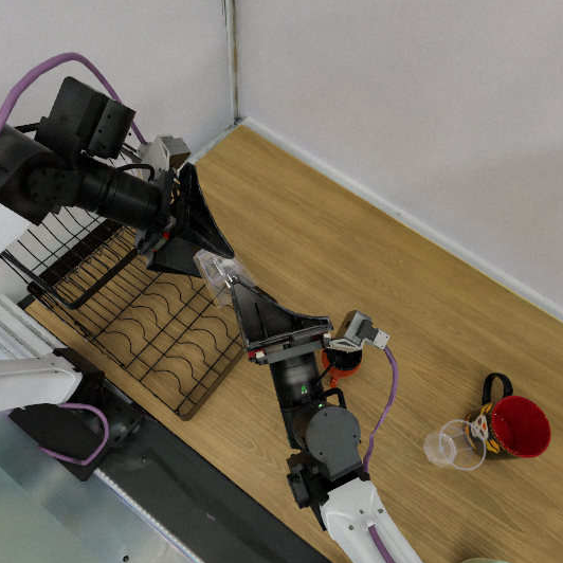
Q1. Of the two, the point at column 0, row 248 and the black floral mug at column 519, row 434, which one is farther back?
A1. the black floral mug at column 519, row 434

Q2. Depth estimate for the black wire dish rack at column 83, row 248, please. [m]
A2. 0.846 m

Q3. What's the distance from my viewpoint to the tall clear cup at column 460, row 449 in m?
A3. 0.741 m

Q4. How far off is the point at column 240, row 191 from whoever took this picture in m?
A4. 1.015 m

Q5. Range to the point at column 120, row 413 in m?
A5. 0.719 m

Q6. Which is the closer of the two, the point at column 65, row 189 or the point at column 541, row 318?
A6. the point at column 65, row 189

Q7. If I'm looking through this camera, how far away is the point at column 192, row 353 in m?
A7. 0.810 m

